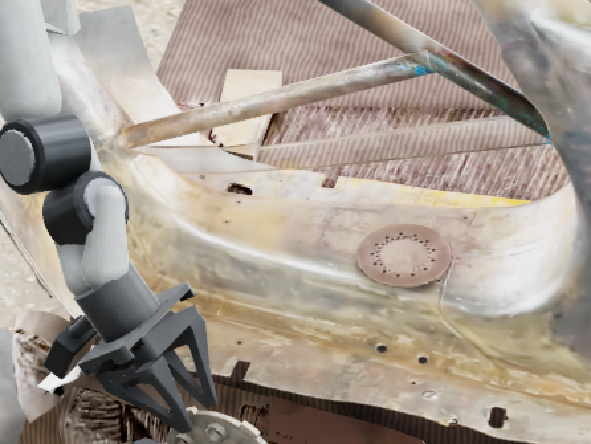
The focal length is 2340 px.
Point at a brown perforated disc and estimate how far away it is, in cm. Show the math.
Position in the image: (403, 252)
Edge pixels: (356, 255), (452, 255)
Size in the image = 452 - 356 = 96 px
Actual size ≈ 9.4 cm
Depth = focal length × actual size / size in the image = 2340 × 9.4 / 96 = 229.1 cm
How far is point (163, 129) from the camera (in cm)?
232.1
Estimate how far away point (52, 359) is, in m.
2.011
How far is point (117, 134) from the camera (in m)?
2.354
